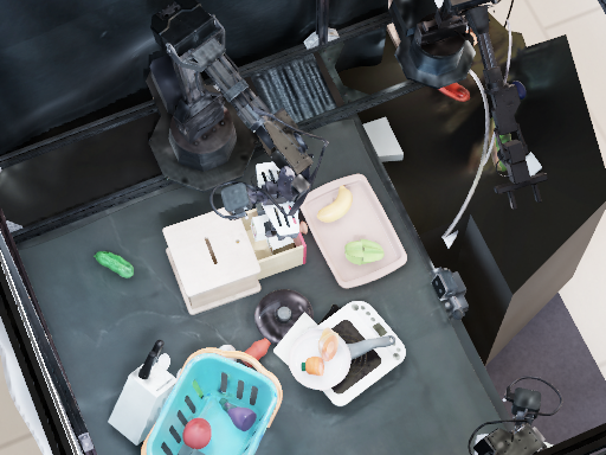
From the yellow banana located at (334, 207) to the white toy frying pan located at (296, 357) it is 0.32 meters.
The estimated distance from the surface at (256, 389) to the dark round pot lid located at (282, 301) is 0.18 meters.
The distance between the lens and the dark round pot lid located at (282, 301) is 2.92 meters.
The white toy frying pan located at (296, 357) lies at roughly 2.85 meters from the camera.
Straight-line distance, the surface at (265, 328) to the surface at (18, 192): 0.58 meters.
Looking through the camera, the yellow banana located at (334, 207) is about 2.97 meters away.
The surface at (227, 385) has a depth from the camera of 2.82 meters.
